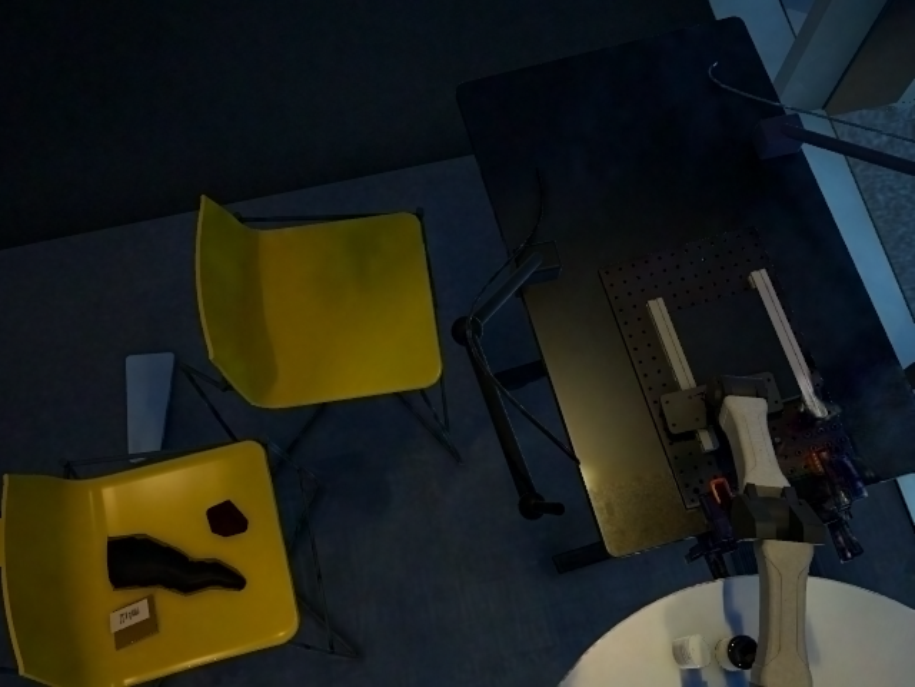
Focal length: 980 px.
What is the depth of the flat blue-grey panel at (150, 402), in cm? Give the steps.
Real size: about 11.5 cm
Edges: (127, 402), (168, 402)
Size in the image = 168 - 127 = 41 px
Distance from the camera = focal length * real size / size in the image = 980 * 11.5 / 41 = 274.9 cm
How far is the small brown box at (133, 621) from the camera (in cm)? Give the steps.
Real size: about 7.4 cm
Edges: (126, 605), (142, 639)
Size in the image = sqrt((142 - 126)^2 + (639 - 605)^2) = 38 px
Distance from the camera = focal length * real size / size in the image = 980 * 7.4 / 38 = 190.8 cm
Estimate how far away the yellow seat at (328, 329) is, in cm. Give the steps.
Real size: about 49.3 cm
Edges: (201, 322), (438, 336)
Size in the image = sqrt((438 - 201)^2 + (336 - 322)^2) = 237 px
Distance from the camera = focal length * real size / size in the image = 980 * 49.3 / 237 = 203.9 cm
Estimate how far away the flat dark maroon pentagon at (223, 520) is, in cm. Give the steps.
Real size: about 6.7 cm
Edges: (210, 527), (241, 513)
Size in the image = sqrt((241 - 210)^2 + (527 - 513)^2) = 34 px
Distance from the camera = focal length * real size / size in the image = 980 * 6.7 / 34 = 193.1 cm
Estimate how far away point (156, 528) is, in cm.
197.4
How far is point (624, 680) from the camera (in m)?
1.528
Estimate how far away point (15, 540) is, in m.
1.765
